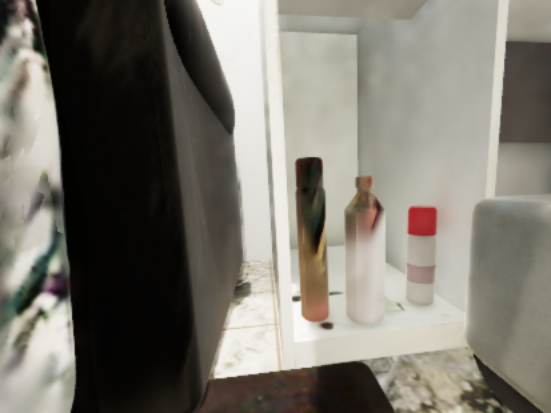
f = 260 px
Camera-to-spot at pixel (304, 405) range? 30.8 centimeters
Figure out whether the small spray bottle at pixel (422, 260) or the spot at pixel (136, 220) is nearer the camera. the spot at pixel (136, 220)
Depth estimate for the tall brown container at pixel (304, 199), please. 42.0 centimeters
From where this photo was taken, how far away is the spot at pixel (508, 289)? 24.3 centimeters
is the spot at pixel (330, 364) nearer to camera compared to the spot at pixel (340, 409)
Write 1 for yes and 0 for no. 0
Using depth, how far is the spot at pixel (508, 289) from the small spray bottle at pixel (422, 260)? 20.6 centimeters
